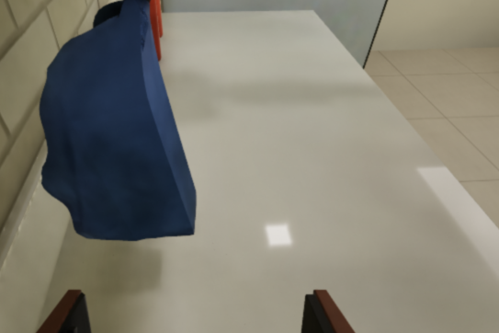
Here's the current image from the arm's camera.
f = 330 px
Sideways distance, fingertips to the blue cloth at (127, 197) in mm? Use signs: + is right. -> -59
How far apart are the jaw tips and pixel (321, 196) in mm? -> 421
In the left-right direction, how far is pixel (67, 200) from the fingers in mm? Use signs: + is right. -> -107
Along the tool's pointing axis, how far past the tip is the blue cloth at (127, 197) in mm? -> 152
What is the remaining forward travel for the fingers to reach pixel (67, 200) in mm? -> 154
